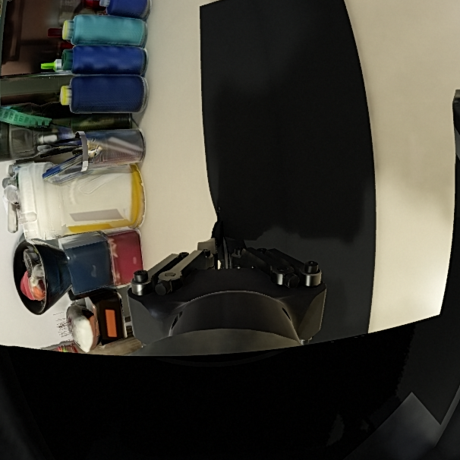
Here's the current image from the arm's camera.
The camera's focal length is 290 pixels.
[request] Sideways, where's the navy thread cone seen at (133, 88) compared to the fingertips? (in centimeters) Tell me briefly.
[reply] 10.7 centimetres left.
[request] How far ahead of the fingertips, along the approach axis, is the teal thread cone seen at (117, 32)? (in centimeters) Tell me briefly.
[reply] Still 13.1 centimetres.
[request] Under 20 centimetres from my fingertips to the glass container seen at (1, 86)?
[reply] No.
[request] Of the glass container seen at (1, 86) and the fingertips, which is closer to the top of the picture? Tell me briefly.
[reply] The glass container seen at (1, 86) is closer to the top edge than the fingertips.
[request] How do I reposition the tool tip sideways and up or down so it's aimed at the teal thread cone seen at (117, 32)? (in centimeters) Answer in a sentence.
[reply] You'd go 12.8 centimetres left and 23.9 centimetres up.
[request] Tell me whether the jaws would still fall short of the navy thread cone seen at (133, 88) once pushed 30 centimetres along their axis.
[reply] No.
